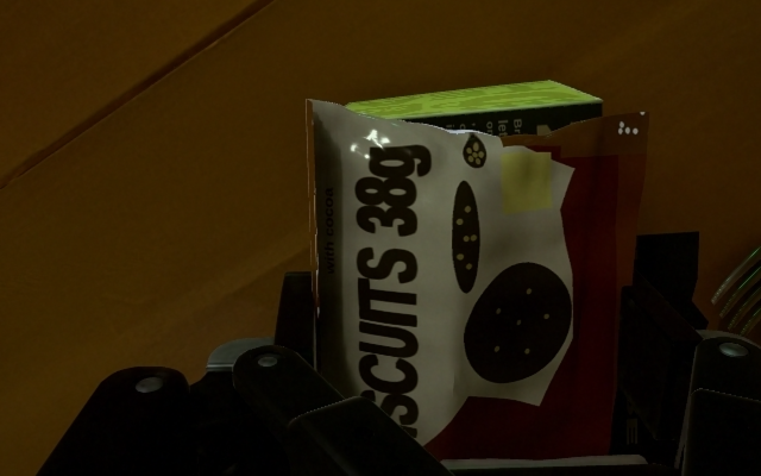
Does the TCP fall short of the metal fork near x=730, y=281 after 5 inches along its heading? Return a boolean. False
side-to-side offset of the metal fork near x=730, y=281 from fingertips
(Unit: inches) A rough figure will do. Say it as you would aloud. Four inches to the right.
